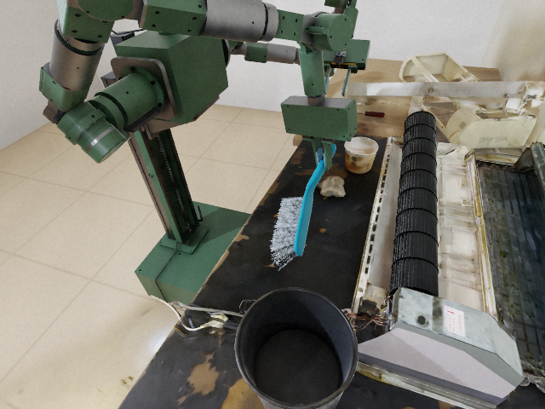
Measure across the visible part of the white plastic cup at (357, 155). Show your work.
Physical size ≈ 9.6 cm
Edge pixels: (345, 155), (375, 155)
Size in pixels = 375 − 345 = 30 px
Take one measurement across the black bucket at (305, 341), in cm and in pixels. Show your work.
Physical size ≈ 18.0 cm
Edge pixels: (235, 348), (358, 348)
Size in pixels = 358 − 235 = 123 px
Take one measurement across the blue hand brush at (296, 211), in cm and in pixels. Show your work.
Physical size ≈ 6.7 cm
Edge pixels: (281, 207), (310, 215)
Size in pixels = √((310 − 281)² + (215 − 207)²) = 30 px
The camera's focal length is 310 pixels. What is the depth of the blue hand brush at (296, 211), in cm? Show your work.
Distance = focal length × physical size / size in pixels = 310 × 6.7 / 30 = 69.2 cm
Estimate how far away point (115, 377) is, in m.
1.33
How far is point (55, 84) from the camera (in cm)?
55.6
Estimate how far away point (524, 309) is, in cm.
64.9
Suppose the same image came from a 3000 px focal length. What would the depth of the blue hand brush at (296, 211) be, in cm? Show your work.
Distance = focal length × physical size / size in pixels = 3000 × 6.7 / 30 = 670.0 cm
